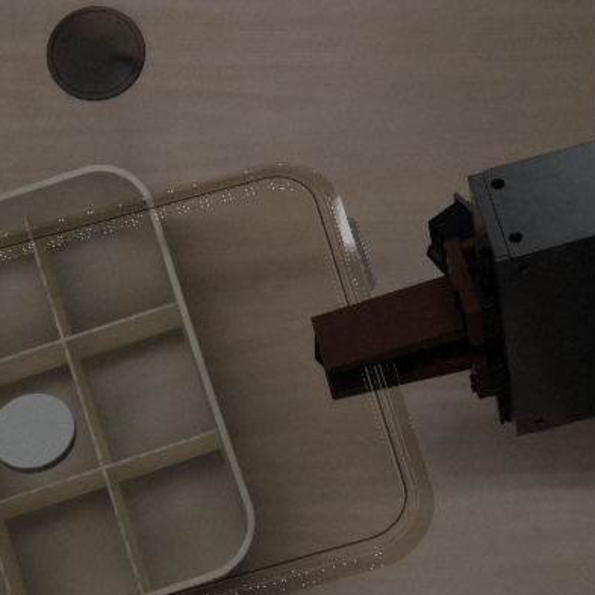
In terms of distance from the camera, by what margin does point 214,61 exceed point 573,288? Answer: Around 240 mm.
What's the camera depth reading for the cable grommet @ 85,68? Answer: Around 1157 mm.
Tell me the distance from the viewpoint to point 477,302. Answer: Around 922 mm.
What distance is point 468,433 from the camera at? Answer: Around 1111 mm.
